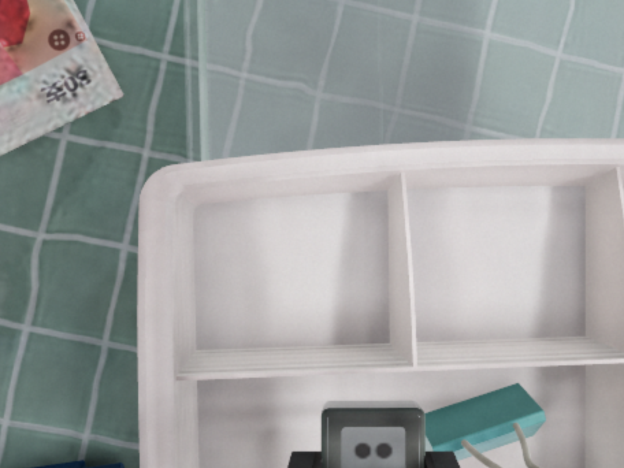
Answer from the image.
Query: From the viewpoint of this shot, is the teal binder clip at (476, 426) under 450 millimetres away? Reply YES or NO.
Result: YES.
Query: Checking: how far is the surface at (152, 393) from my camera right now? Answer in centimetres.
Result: 20
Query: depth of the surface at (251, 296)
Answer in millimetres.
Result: 239
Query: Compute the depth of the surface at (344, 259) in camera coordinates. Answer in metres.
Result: 0.24
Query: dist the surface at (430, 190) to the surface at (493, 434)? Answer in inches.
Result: 3
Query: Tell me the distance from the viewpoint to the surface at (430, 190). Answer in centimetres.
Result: 24
